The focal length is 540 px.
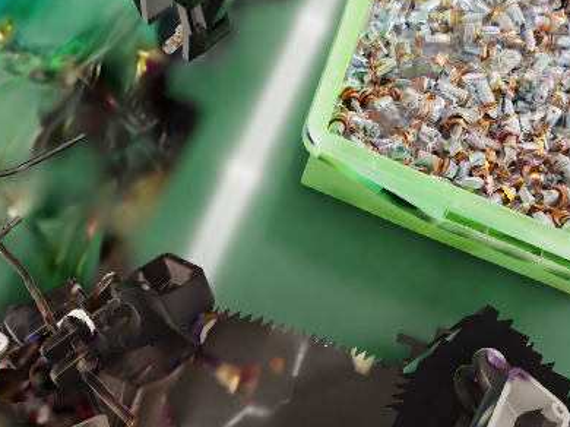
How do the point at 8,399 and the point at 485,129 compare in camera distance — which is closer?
the point at 8,399

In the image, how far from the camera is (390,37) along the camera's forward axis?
0.420 m

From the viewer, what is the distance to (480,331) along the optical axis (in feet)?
0.953

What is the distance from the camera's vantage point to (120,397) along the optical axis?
28.5cm

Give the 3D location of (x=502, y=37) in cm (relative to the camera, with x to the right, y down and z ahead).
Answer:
(16.8, -13.6, 41.5)

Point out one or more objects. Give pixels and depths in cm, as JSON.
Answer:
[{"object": "green plastic bin", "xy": [521, 250], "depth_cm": 32.9}]

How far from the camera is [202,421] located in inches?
9.68

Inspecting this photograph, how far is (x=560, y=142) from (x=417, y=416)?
234 millimetres

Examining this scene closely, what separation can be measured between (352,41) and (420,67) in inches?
2.81

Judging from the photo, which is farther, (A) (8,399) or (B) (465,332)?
(B) (465,332)

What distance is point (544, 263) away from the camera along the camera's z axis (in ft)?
1.093

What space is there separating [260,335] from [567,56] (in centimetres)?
32.6

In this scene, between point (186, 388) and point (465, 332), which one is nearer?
point (186, 388)

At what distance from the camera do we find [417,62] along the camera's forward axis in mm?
395

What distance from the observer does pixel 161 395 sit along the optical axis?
10.25 inches

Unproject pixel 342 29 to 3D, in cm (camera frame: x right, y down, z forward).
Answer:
(3.8, -11.9, 34.9)

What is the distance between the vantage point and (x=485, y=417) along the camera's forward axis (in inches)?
7.91
